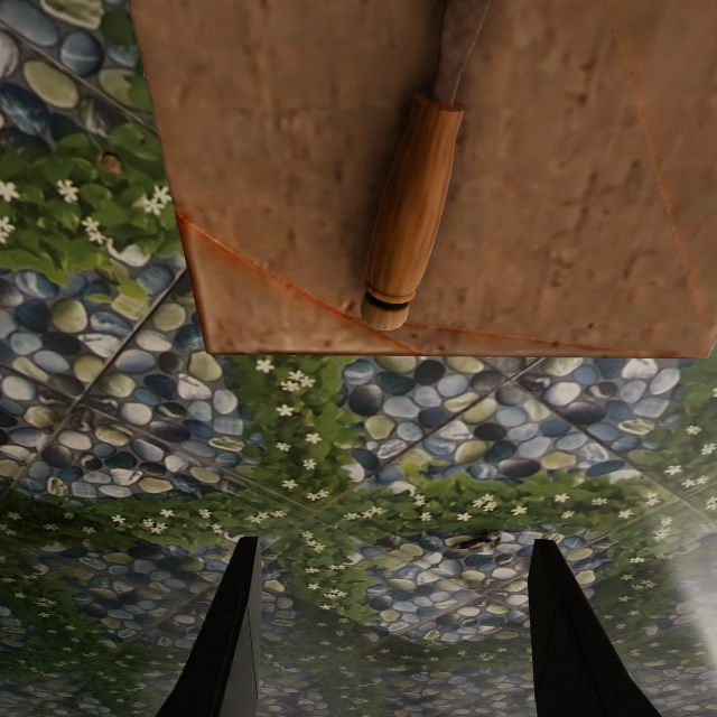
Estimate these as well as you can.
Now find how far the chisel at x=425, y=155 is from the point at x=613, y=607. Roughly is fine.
~49 inches.
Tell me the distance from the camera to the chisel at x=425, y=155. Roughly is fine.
~8 inches.
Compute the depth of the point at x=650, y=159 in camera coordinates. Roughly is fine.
~9 inches.
